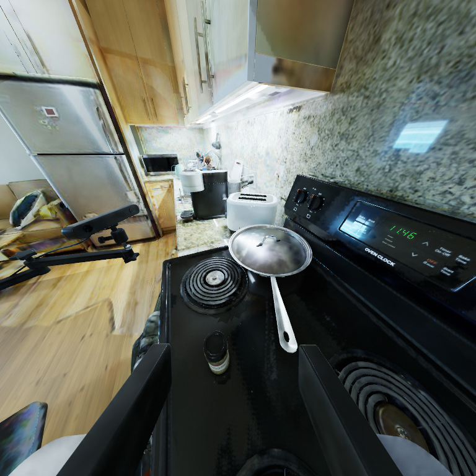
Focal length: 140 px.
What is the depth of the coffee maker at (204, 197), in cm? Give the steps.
Actual span ≈ 30.0 cm
Edges: (203, 171), (205, 219)
Span in pixels = √((205 − 203)² + (219 − 171)²) = 48 px
Depth = focal length × actual span ÷ span in pixels = 140 × 30.0 ÷ 48 = 87.5 cm
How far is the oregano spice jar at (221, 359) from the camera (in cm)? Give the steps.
Actual span ≈ 4.2 cm
Edges: (209, 365), (229, 356)
Span in pixels = √((229 − 209)² + (365 − 356)²) = 22 px
Depth = focal length × actual span ÷ span in pixels = 140 × 4.2 ÷ 22 = 26.7 cm
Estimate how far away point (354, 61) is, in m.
0.39
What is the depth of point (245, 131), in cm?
103.3
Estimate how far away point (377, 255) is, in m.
0.35
